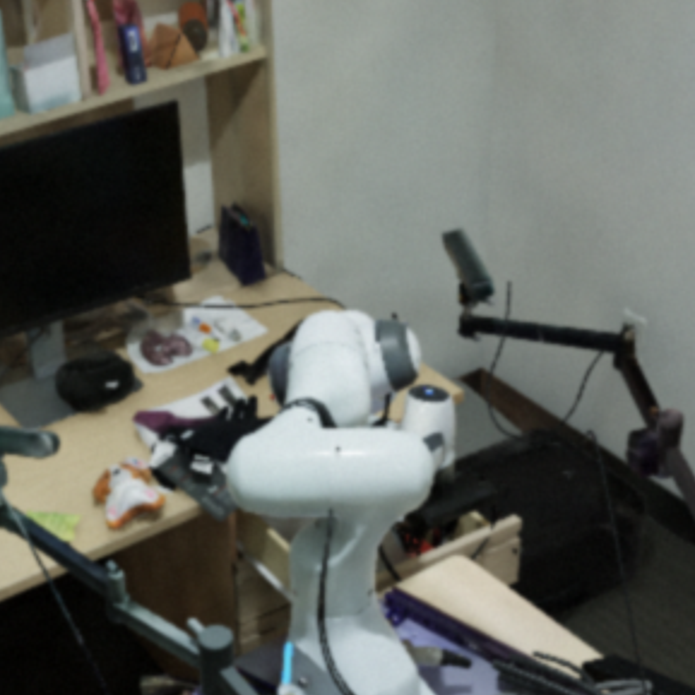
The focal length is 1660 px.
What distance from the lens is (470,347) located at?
13.918ft

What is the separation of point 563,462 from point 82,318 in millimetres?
1189

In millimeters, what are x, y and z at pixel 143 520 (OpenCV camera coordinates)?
(-335, 285, 2706)

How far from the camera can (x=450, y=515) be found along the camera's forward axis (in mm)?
2771

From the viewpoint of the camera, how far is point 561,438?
3.840 meters

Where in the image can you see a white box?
(54, 75)

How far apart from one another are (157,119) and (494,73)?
1225 mm

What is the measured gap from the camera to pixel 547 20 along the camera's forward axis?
3.673 meters

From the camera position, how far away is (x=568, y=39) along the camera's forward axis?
3.637 metres

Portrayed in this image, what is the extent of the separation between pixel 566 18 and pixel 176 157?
1.092m

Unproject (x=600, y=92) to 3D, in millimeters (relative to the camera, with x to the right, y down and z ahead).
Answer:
(531, -539, 3611)

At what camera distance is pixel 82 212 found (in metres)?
2.870

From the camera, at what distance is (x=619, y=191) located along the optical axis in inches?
144.19

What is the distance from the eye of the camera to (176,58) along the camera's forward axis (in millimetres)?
3067
